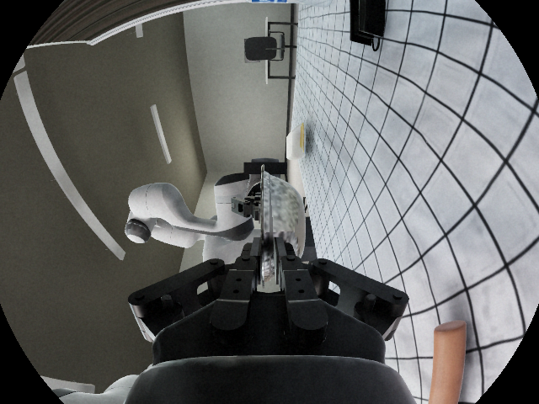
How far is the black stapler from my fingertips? roughly 0.279 m
